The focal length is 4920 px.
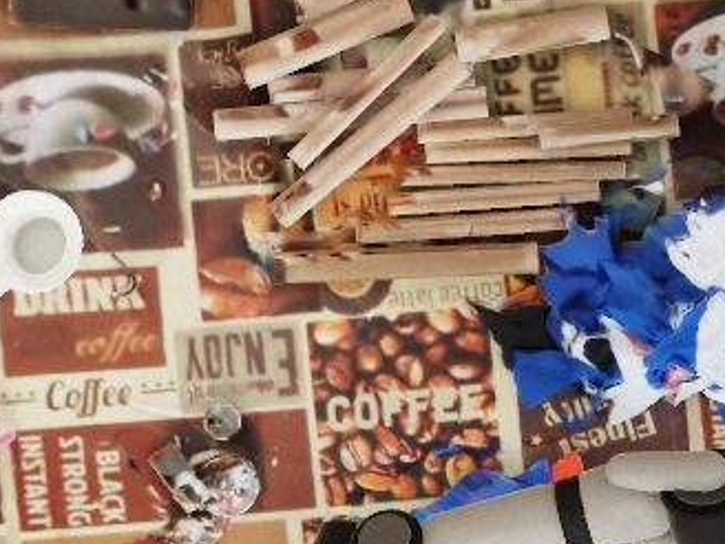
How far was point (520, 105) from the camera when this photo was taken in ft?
14.837

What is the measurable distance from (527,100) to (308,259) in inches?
9.83

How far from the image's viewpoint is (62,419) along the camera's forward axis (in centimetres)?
452.4

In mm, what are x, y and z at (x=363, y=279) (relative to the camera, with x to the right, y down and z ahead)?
(1, 7, 4502)

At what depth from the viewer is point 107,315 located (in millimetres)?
4527

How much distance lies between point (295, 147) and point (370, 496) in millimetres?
328

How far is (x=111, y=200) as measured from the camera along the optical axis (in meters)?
4.531

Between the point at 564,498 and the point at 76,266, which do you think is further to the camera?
the point at 76,266

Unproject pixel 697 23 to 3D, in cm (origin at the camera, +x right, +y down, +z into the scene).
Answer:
(30.7, -22.8, 452.0)

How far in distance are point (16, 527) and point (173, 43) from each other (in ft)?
1.538

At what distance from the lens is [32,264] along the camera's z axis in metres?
4.525

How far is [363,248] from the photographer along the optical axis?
4.521 m

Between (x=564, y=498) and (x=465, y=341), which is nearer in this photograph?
(x=564, y=498)

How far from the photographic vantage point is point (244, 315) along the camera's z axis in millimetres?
4522

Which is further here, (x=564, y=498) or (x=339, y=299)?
(x=339, y=299)

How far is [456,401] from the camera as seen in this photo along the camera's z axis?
177.65 inches

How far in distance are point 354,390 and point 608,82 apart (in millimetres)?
366
